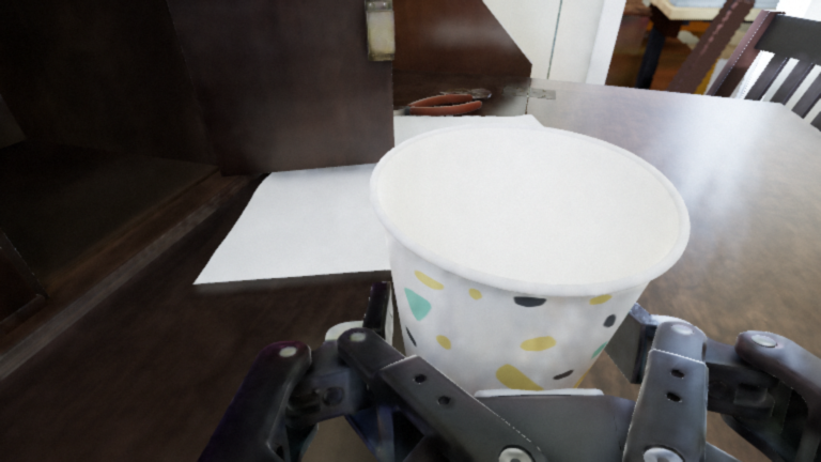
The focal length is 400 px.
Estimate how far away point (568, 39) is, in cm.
96.6
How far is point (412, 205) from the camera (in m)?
0.149
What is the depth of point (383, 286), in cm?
15.3
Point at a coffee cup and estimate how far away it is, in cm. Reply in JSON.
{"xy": [495, 225], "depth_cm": 17.3}
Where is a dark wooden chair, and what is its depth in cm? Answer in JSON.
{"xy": [791, 33], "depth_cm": 74.4}
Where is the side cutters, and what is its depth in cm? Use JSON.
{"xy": [417, 106], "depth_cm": 49.5}
